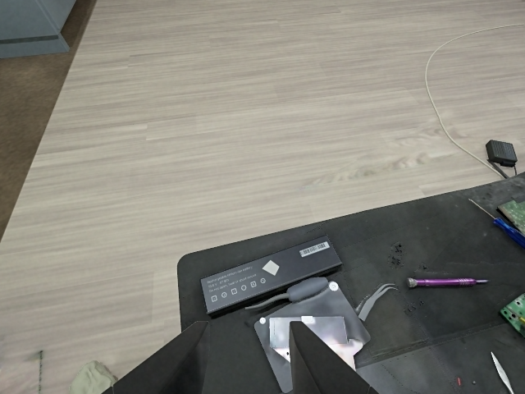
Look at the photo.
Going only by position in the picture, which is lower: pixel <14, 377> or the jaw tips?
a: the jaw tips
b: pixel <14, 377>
b
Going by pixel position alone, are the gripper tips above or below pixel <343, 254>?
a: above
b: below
b
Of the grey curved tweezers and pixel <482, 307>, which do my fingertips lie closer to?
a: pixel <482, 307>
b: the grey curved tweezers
b
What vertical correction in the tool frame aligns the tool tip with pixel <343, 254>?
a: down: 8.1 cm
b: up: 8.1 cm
a
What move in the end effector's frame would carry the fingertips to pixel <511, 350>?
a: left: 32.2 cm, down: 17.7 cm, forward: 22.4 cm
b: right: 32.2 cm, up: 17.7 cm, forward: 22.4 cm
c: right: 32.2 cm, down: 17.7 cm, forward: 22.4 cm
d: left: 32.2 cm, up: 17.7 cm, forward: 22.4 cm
c
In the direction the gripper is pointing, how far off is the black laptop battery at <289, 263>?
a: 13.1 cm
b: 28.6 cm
b
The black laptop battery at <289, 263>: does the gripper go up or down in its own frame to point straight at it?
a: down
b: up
a
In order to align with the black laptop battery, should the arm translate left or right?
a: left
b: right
b
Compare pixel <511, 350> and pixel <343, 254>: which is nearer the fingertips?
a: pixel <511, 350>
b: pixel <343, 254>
b
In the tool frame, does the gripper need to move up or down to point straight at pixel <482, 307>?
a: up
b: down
b
